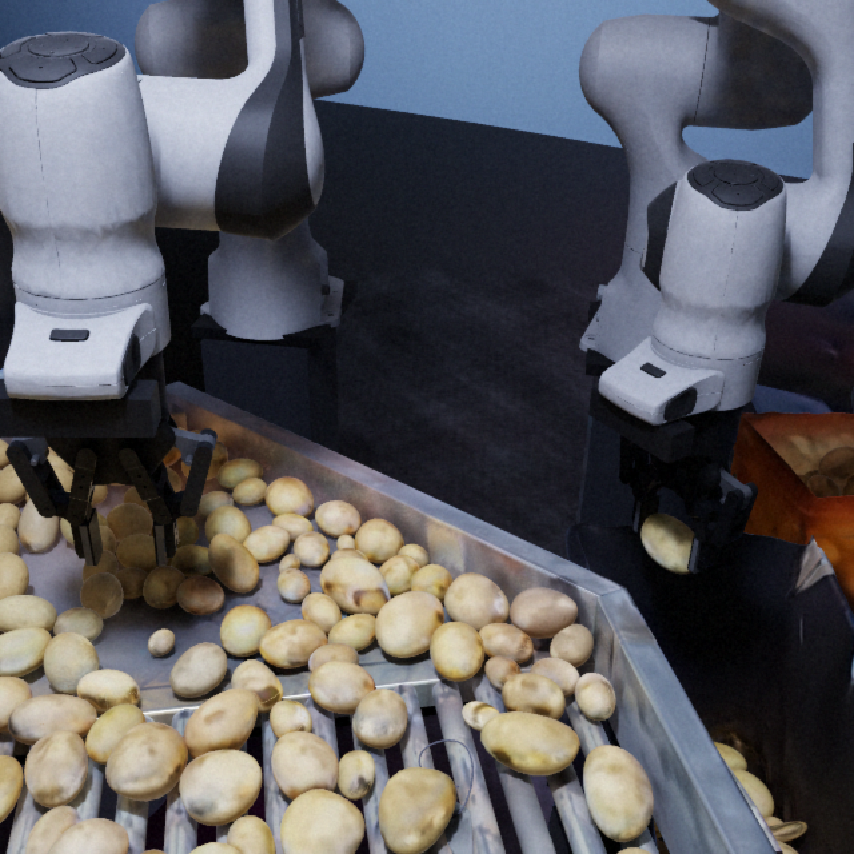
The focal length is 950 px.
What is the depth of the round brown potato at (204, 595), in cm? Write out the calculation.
True span ≈ 3.7 cm
Edges: (176, 595), (223, 595)
Apparent span = 223 - 176 = 47 px
Depth = focal length * true span / apparent span = 950 * 3.7 / 47 = 74.8 cm
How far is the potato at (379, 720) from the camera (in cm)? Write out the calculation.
True span ≈ 4.0 cm
Edges: (367, 745), (394, 691)
Apparent span = sqrt((394 - 367)^2 + (745 - 691)^2) = 60 px
Depth = focal length * true span / apparent span = 950 * 4.0 / 60 = 63.3 cm
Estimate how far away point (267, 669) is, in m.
0.679
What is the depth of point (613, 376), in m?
0.751
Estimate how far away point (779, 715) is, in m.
0.993
